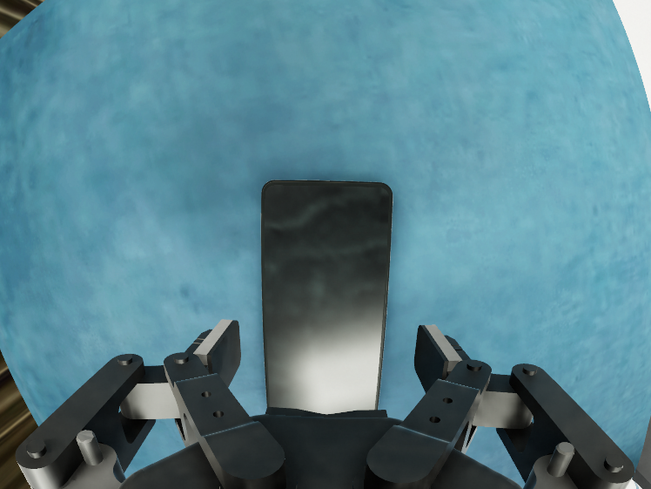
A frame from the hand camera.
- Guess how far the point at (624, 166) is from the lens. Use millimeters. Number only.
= 183
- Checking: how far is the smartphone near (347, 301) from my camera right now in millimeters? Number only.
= 192
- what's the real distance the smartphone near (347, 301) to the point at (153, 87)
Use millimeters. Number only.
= 177
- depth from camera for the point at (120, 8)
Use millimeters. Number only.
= 174
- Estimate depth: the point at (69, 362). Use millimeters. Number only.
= 213
